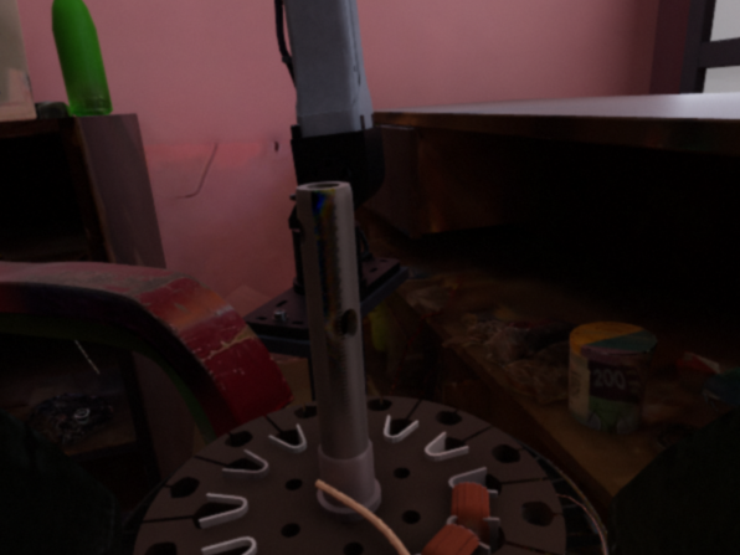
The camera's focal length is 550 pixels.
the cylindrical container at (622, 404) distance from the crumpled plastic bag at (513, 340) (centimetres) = 17.5
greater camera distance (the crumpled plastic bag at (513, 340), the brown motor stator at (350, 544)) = crumpled plastic bag
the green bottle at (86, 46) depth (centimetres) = 101.2
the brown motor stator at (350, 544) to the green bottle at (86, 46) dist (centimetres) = 111.2
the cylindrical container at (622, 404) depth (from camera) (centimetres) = 58.0
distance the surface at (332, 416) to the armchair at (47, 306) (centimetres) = 26.7
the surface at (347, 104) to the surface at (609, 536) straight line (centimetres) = 39.3
